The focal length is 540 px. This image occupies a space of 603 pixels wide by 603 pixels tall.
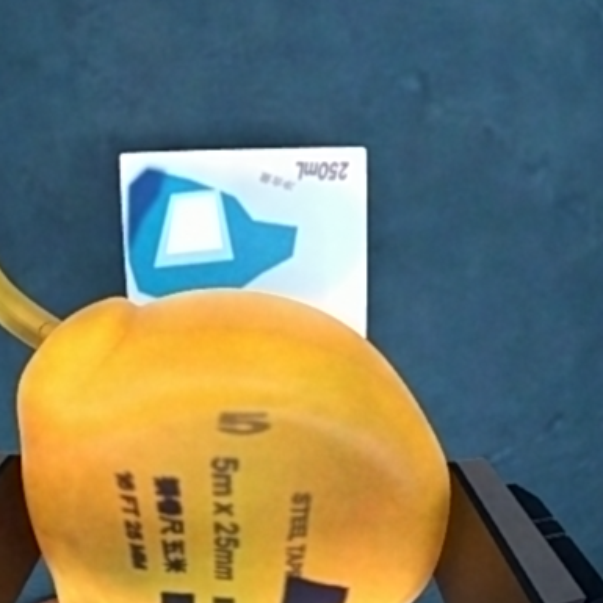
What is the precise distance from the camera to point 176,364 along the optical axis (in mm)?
65

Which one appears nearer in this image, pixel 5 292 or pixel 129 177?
pixel 5 292

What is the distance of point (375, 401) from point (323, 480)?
12 mm

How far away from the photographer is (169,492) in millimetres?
66

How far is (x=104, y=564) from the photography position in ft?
0.22

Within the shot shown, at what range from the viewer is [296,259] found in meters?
0.14

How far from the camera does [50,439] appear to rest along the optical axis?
0.204 feet

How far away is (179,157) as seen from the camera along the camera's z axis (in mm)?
128

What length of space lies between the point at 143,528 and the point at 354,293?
88 millimetres

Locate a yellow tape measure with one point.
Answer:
(238, 412)

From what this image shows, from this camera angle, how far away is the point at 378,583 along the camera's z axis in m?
0.07

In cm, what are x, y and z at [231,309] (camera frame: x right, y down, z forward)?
(-1.0, 0.1, 7.6)

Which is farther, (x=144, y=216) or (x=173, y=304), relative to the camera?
(x=144, y=216)

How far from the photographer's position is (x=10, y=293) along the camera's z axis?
82 mm

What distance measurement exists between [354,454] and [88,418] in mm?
34

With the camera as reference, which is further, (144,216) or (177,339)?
(144,216)

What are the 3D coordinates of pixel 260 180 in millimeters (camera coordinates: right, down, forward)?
(-10, -30, 130)

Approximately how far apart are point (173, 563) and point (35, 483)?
22 mm
